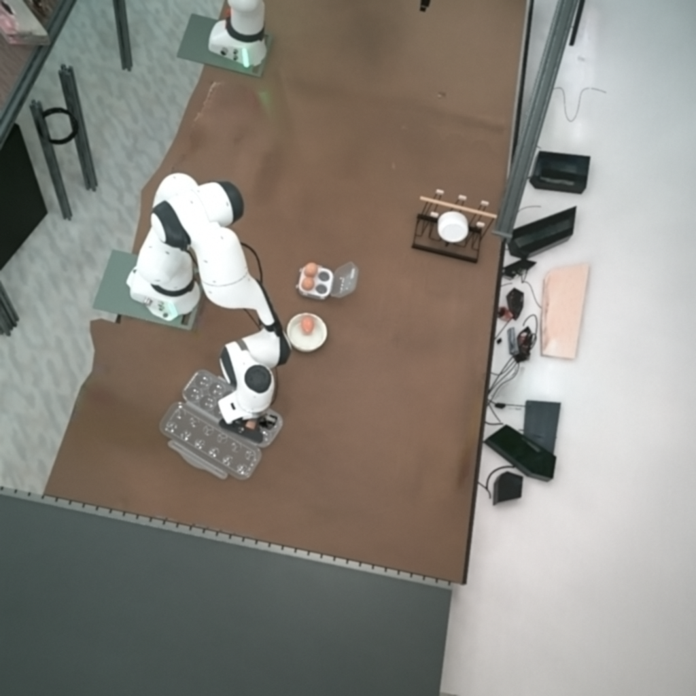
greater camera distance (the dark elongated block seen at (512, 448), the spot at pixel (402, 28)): The spot at pixel (402, 28).
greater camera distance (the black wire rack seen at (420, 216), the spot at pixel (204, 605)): The black wire rack seen at (420, 216).
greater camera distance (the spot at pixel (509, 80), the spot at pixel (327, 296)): The spot at pixel (509, 80).
